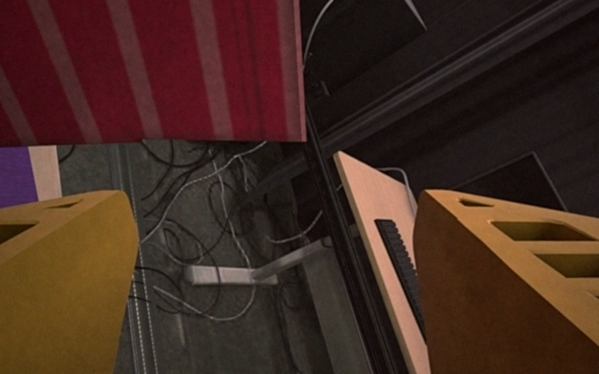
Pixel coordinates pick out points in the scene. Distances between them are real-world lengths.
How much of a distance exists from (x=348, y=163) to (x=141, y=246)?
2.400 ft

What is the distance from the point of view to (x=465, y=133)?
1.92 metres

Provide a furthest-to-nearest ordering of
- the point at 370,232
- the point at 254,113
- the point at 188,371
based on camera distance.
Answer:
the point at 188,371 → the point at 370,232 → the point at 254,113

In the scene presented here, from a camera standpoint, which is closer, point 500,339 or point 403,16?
point 500,339

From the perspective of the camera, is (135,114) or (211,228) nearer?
(135,114)

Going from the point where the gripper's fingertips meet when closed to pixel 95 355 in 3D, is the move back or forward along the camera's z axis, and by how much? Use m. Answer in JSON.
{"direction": "back", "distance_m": 0.017}

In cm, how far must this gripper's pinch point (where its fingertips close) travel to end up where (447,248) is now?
3.5

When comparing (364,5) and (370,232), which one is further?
(364,5)

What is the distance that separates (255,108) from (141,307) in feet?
4.35

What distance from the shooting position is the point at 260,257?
195.6 cm

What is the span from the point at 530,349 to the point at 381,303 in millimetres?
2027

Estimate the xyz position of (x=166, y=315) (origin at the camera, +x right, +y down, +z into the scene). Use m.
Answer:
(-0.434, 0.419, 1.405)

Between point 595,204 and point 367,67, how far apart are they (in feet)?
3.44

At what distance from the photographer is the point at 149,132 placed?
0.15m

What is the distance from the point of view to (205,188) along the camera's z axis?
1857 millimetres

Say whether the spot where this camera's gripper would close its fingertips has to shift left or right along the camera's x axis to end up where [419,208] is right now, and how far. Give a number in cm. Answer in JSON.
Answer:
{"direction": "right", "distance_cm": 2.9}

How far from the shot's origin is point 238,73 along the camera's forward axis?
137 mm

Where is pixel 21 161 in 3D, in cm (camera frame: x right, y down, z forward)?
(-27.8, -2.5, 43.1)

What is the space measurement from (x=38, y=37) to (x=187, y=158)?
176.3cm

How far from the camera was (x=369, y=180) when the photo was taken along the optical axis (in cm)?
137.4

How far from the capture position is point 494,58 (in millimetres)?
1504

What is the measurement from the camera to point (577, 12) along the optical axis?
4.507ft

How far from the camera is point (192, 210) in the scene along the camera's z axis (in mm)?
1733

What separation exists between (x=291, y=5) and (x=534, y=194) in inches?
55.18

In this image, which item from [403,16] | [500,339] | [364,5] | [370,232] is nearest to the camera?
[500,339]

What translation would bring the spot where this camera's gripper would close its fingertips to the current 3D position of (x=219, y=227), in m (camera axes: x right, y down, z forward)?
(-0.333, 0.165, 1.733)

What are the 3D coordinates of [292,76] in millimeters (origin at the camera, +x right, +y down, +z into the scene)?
(-2, -35, 135)
